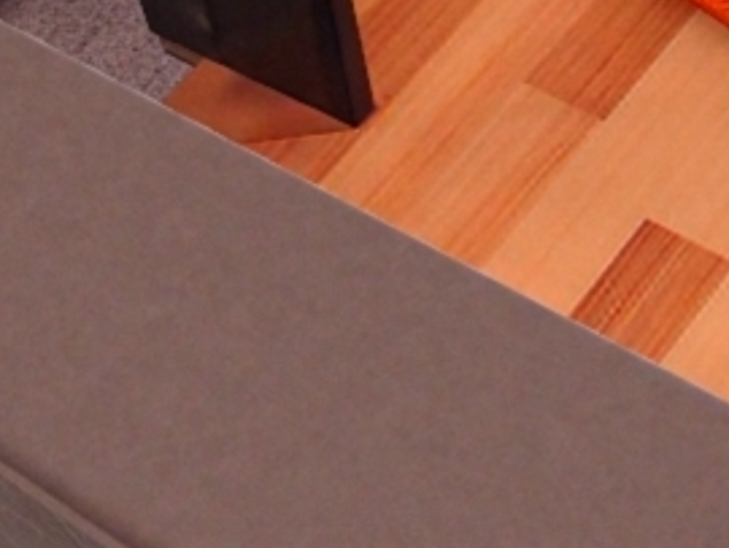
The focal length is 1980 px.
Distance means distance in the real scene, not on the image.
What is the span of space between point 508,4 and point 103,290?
1.224ft

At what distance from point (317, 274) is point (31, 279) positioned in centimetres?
3.9

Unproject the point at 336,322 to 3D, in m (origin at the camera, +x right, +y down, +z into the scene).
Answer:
(-0.004, 0.006, 0.253)

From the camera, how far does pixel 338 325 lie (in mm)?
253

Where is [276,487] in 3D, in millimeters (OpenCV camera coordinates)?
(-11, 26, 240)

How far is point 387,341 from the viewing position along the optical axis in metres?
0.250

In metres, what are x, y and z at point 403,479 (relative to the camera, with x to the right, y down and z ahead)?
(0.005, 0.025, 0.238)

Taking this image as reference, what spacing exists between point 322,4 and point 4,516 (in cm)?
27.2

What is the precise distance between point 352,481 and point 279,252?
3.7 cm

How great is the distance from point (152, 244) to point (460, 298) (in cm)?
4.3

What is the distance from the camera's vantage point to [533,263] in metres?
0.559

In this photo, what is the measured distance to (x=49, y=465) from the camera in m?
0.248

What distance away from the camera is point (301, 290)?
0.843 feet

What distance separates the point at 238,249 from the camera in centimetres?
26.2

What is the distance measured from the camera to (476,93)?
0.598 metres

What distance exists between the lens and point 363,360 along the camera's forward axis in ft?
0.817

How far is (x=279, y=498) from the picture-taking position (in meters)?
0.240
